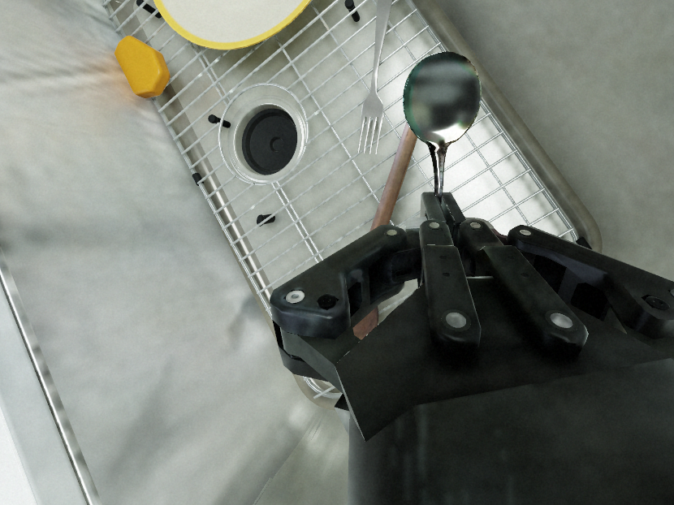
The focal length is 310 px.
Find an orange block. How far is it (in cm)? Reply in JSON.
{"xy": [140, 58], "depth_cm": 40.6}
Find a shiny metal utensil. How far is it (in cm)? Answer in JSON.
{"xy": [452, 80], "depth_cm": 15.3}
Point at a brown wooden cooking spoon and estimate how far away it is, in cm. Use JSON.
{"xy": [397, 175], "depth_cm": 33.5}
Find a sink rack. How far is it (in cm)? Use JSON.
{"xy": [196, 179], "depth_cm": 40.8}
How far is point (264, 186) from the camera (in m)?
0.422
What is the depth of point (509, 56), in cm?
27.7
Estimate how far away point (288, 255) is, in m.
0.414
